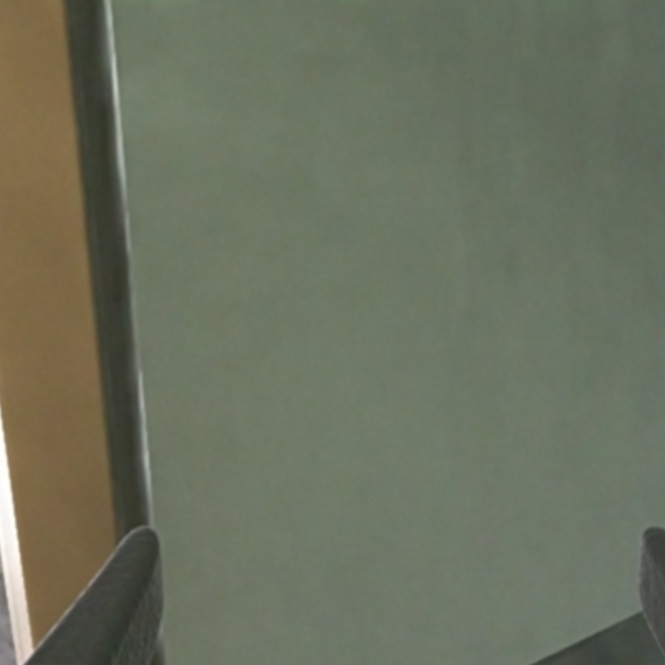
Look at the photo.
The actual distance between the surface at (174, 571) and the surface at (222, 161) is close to 0.113 m.
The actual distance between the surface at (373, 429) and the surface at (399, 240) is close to 0.059 m.
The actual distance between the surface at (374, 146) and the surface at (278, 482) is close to 0.099 m.
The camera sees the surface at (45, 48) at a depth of 0.165 m.
